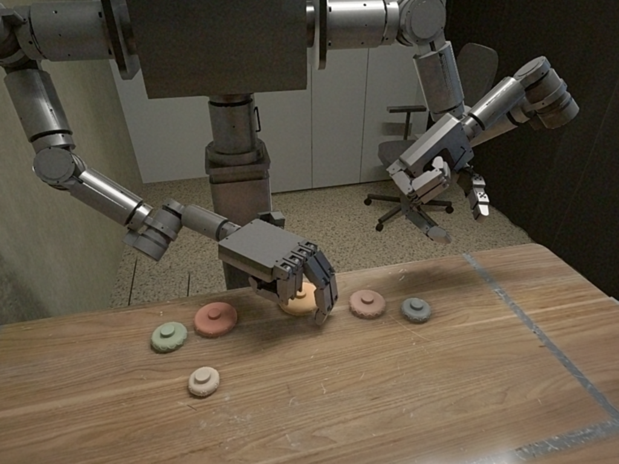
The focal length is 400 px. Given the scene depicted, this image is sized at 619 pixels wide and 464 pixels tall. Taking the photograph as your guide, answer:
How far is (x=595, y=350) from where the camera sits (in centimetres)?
73.4

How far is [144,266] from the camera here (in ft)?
7.801

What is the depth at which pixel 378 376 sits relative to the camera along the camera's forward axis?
69.1 cm

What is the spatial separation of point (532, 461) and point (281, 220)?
57.0cm

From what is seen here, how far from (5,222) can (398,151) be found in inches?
83.37

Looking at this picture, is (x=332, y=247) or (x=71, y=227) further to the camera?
(x=332, y=247)

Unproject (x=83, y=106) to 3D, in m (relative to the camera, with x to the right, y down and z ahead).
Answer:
(-1.233, -0.683, 2.153)

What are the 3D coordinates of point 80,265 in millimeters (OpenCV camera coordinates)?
(-1053, 154, 1815)

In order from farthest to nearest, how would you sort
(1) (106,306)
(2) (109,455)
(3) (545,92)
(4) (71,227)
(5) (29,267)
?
(1) (106,306)
(4) (71,227)
(5) (29,267)
(3) (545,92)
(2) (109,455)

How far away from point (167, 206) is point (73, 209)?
130.1cm

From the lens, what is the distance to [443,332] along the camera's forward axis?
77.4 centimetres

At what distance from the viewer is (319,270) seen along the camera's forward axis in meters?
0.736

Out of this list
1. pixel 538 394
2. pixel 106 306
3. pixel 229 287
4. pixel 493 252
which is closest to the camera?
pixel 538 394

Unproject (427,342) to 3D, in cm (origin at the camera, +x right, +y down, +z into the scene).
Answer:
(22.5, 21.1, 75.3)

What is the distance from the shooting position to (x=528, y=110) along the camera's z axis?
756 millimetres

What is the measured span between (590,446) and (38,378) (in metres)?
0.900

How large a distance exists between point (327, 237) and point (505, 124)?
187.5 cm

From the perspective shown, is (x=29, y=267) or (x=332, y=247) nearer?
(x=29, y=267)

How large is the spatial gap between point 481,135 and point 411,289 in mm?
360

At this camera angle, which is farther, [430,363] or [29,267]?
[29,267]

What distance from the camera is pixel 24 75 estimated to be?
2.531 ft

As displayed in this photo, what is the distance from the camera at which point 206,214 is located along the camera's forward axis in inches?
31.06

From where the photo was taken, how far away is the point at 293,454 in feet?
1.902
